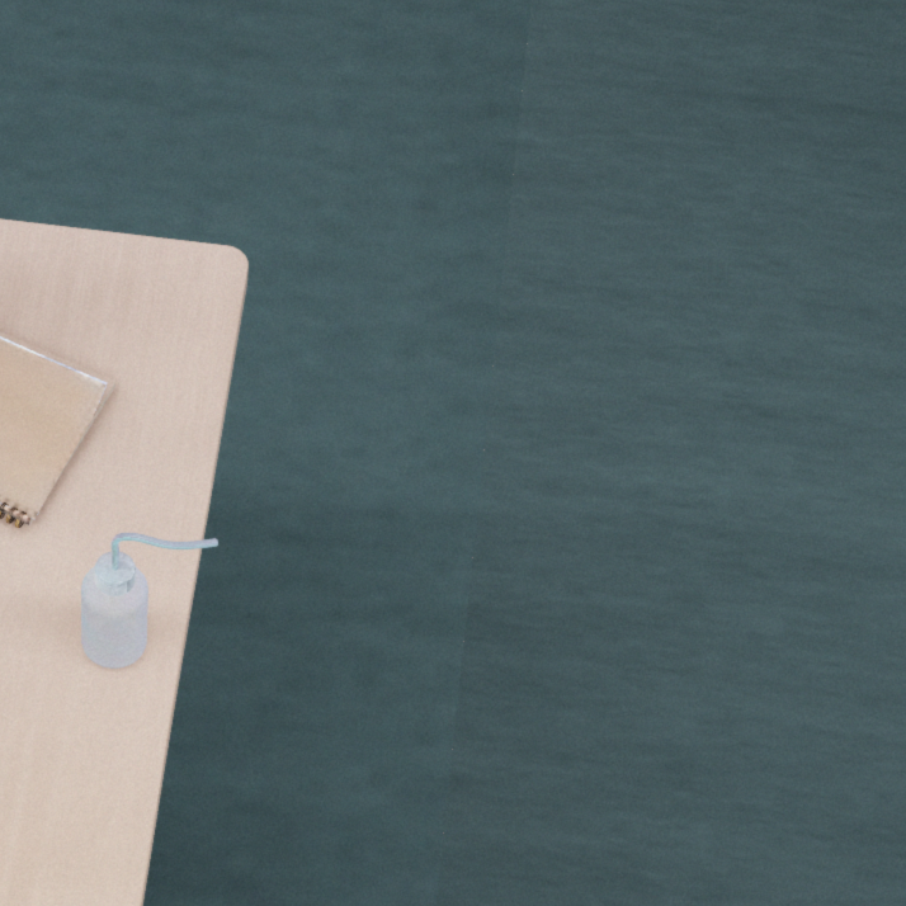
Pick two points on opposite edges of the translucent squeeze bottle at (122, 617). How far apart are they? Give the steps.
Real span ≈ 5.1 cm
Edges: (81, 617), (146, 617)
Span in the image = 146 - 81 = 65 px
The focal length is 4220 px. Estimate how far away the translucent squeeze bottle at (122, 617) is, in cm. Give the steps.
Distance = focal length · real span / span in the image = 4220 · 5.1 / 65 = 331.1 cm
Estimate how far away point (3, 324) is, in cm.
348.9
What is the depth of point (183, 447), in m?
3.433
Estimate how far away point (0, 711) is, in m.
3.285
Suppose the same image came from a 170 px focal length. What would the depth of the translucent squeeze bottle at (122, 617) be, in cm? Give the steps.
Distance = focal length · real span / span in the image = 170 · 5.1 / 65 = 13.3 cm
